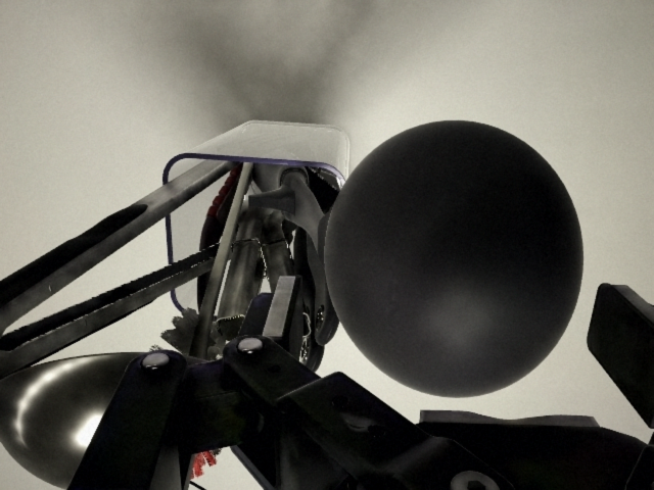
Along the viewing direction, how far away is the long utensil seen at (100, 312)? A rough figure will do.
About 9 in
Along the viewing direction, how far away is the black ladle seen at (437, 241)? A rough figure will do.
About 6 in
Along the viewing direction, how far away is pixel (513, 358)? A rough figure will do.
About 6 in
